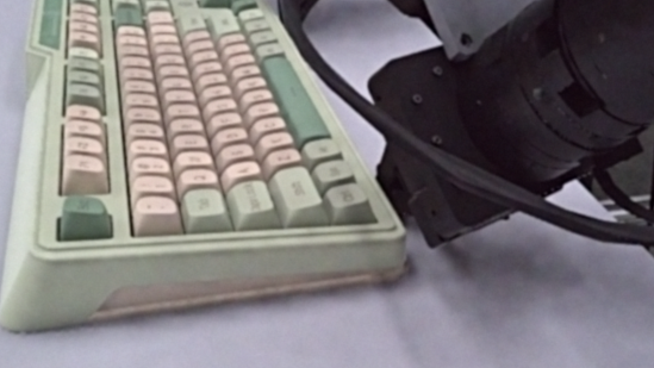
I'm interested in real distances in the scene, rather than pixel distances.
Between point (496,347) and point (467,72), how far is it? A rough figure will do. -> That's roughly 10 cm.
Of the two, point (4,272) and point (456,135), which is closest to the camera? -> Point (456,135) is closer.
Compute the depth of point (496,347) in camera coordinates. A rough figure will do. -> I'd estimate 35 cm.
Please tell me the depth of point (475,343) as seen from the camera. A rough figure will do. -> It's 35 cm away.
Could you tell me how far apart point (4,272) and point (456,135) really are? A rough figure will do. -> Roughly 19 cm in a straight line.
